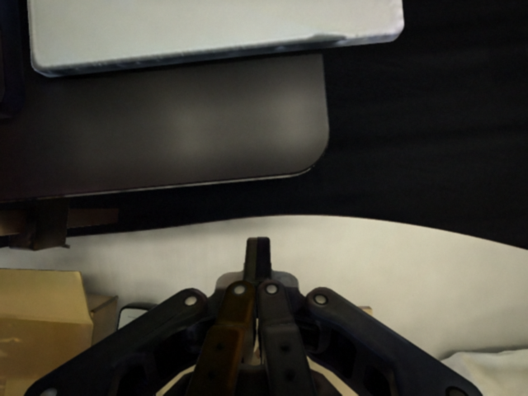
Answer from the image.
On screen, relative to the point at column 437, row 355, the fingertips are higher.
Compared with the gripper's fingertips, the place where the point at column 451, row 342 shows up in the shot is lower.
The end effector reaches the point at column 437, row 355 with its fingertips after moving 17.8 centimeters right, 17.6 centimeters down and 7.2 centimeters forward.
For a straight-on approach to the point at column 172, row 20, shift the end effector 4.3 centimeters left and 11.3 centimeters up.
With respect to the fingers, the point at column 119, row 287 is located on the left.
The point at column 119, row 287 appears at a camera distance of 31.0 centimeters.
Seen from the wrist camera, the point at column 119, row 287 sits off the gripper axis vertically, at 11.8 centimeters down.
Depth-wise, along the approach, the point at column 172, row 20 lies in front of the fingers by 3.7 centimeters.
